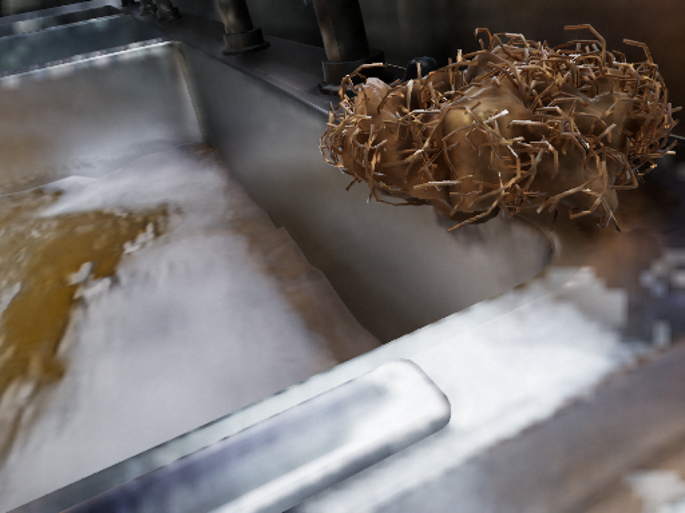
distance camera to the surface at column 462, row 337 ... 9.0 centimetres.
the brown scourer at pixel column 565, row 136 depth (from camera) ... 10.4 centimetres.
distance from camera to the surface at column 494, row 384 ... 8.0 centimetres.
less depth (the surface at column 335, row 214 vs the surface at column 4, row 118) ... The surface at column 335, row 214.
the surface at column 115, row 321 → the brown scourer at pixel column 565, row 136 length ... 26.0 centimetres.
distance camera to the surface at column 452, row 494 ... 6.2 centimetres.
